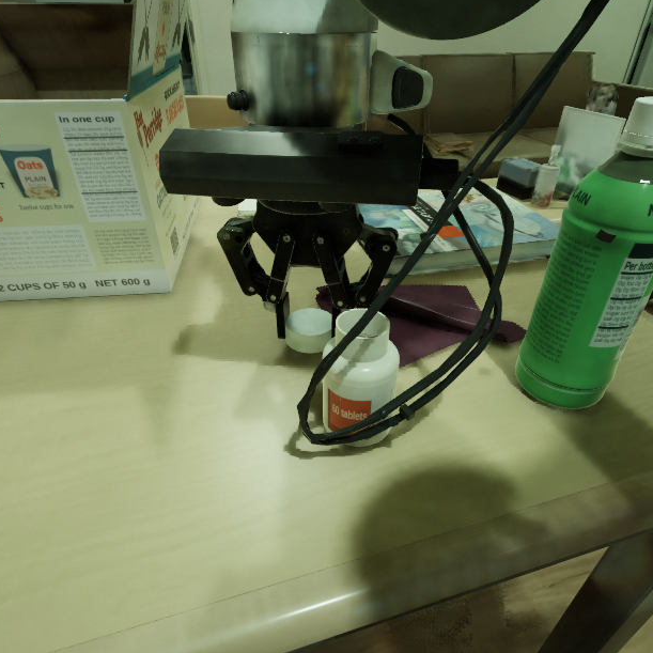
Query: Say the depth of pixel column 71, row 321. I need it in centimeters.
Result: roughly 44.2 centimetres
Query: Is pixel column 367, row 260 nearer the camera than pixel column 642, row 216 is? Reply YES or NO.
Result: NO
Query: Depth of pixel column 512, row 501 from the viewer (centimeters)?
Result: roughly 27.7 centimetres
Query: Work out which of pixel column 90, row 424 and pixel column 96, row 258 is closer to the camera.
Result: pixel column 90, row 424
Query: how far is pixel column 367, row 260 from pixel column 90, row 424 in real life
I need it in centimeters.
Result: roughly 35.0 centimetres
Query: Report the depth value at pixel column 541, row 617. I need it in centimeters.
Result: roughly 91.6 centimetres
